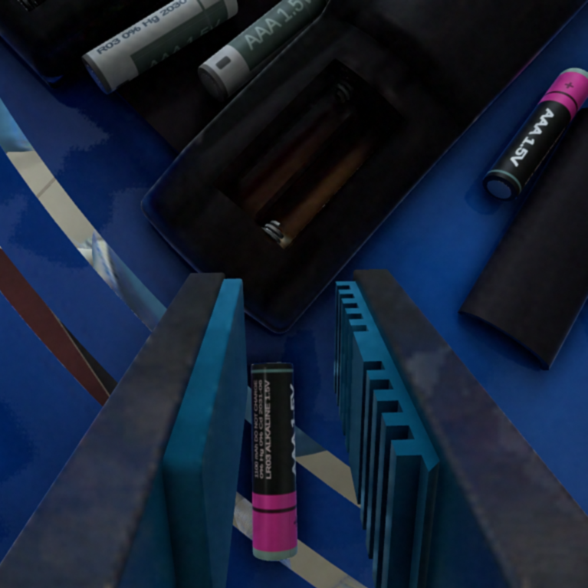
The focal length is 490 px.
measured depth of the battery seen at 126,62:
0.12 m
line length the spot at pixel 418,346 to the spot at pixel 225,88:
0.10 m
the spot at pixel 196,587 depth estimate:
0.04 m
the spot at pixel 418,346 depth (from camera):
0.05 m
